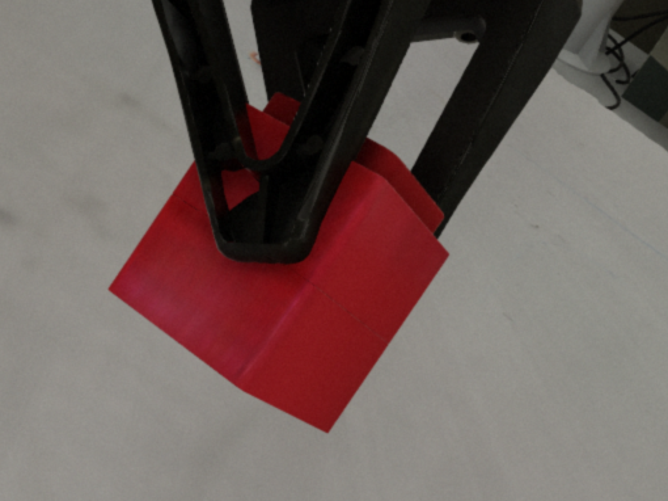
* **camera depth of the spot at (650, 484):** 14.5 in
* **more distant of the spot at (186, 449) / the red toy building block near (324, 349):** the spot at (186, 449)
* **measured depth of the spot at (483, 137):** 7.3 in
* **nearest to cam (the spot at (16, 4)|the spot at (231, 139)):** the spot at (231, 139)
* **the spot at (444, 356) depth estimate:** 14.6 in
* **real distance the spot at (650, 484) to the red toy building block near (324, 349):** 9.9 in
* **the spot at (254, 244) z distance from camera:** 5.8 in
